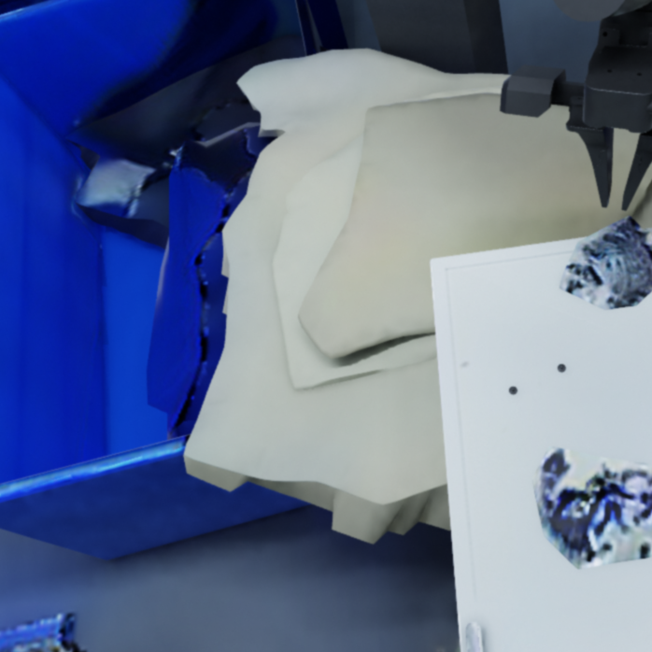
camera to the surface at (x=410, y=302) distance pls 0.925 m
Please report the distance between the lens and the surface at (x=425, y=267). 0.926 m
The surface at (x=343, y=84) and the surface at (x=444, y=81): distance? 0.154 m
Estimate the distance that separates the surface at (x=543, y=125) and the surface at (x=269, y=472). 0.507 m
